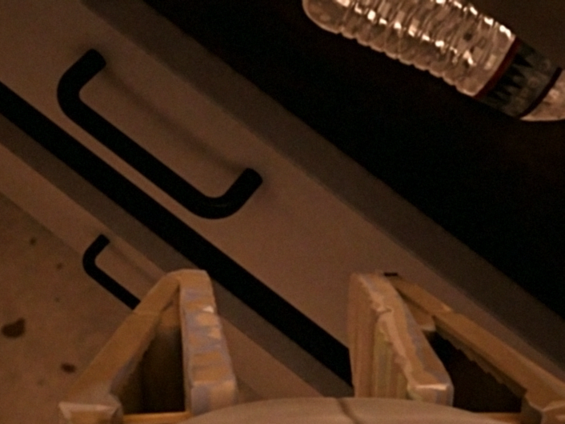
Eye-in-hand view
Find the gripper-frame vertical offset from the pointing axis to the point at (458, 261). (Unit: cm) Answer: 1.5cm down
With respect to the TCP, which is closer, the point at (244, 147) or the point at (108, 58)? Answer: the point at (244, 147)
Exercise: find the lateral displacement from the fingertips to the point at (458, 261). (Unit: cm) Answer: 7.1cm right
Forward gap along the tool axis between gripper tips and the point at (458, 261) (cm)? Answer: approximately 6.7cm
